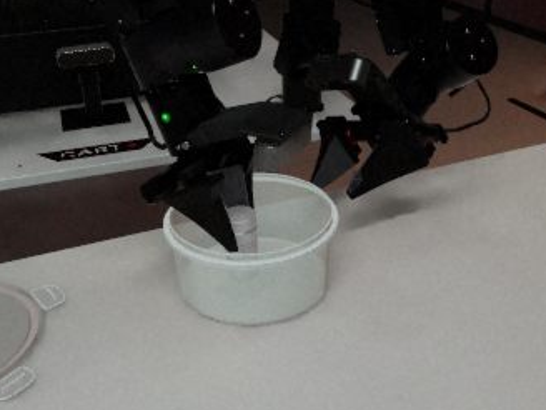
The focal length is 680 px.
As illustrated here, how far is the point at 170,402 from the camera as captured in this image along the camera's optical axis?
1.696ft

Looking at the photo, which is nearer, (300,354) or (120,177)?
(300,354)

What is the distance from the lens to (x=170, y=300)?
0.63 metres

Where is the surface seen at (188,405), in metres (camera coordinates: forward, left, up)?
(0.513, 0.063, -0.151)

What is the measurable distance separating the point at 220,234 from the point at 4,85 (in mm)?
587

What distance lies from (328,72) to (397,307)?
0.24m

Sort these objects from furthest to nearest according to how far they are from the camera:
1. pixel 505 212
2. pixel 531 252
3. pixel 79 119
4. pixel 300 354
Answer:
pixel 79 119 → pixel 505 212 → pixel 531 252 → pixel 300 354

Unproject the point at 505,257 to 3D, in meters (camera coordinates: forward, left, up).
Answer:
(0.672, -0.230, -0.052)

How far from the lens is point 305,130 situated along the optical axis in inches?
22.51

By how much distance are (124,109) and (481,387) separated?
73.0 centimetres

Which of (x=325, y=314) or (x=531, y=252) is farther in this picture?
(x=531, y=252)

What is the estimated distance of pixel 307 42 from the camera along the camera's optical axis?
3.099 feet

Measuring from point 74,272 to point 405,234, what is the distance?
34.1 centimetres

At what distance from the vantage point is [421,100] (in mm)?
716

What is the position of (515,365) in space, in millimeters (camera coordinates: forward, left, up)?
(538, -192, -127)

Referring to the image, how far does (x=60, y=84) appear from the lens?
3.458ft

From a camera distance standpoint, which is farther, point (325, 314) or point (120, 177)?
point (120, 177)

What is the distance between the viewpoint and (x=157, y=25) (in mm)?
540

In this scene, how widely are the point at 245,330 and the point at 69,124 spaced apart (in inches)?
22.02

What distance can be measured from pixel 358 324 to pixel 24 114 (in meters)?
0.71

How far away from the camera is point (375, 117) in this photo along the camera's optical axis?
0.72 meters

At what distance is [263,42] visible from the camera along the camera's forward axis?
4.553ft

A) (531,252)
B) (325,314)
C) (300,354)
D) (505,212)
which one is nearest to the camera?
(300,354)
